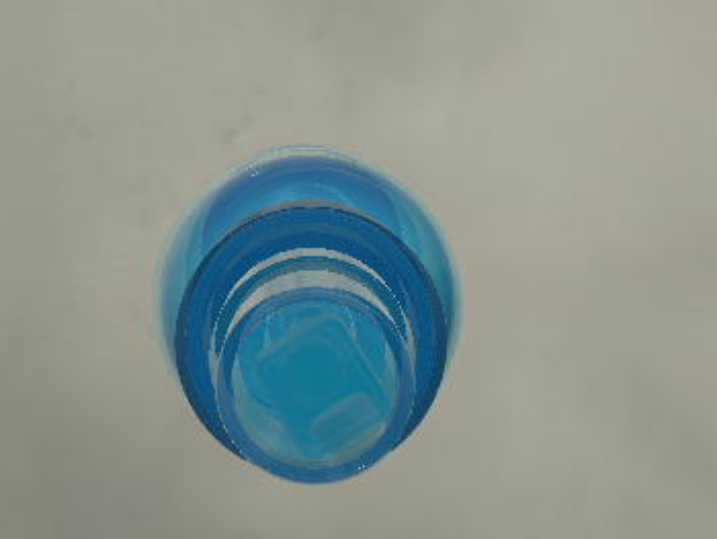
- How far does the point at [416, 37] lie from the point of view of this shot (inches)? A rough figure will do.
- 9 inches
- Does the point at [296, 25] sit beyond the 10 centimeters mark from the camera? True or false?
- true
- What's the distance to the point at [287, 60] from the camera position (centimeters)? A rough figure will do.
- 22 centimeters
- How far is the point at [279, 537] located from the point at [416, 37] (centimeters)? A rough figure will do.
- 8 centimeters
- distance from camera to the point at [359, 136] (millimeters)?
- 224 millimeters
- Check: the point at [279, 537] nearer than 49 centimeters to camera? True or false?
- true
